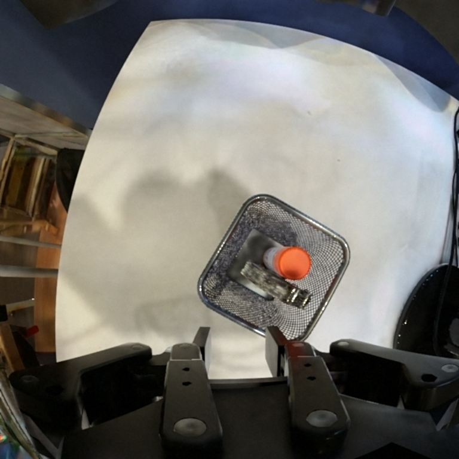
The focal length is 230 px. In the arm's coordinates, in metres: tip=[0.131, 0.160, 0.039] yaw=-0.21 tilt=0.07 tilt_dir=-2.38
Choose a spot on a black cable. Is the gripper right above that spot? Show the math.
Black cable: at (454, 232)
Going straight down, the gripper lands at: (238, 323)
Error right in the image ≈ 0.356 m
Error up in the image ≈ 0.073 m
Image right, in the arm's axes = (cos(yaw), sin(yaw)) = (cos(-0.21), sin(-0.21)) = (0.978, -0.208)
Image up, in the arm's axes = (-sin(yaw), cos(yaw)) = (0.208, 0.978)
Move = error right × image right + error up × image up = 0.356 × (0.978, -0.208) + 0.073 × (0.208, 0.978) = (0.363, -0.003) m
Target = tip + move = (0.131, 0.160) + (0.363, -0.003) = (0.494, 0.157) m
Distance to move = √(0.363² + (-0.003)²) = 0.363 m
Lined up (within 0.02 m)? 0.363 ≥ 0.02, so no
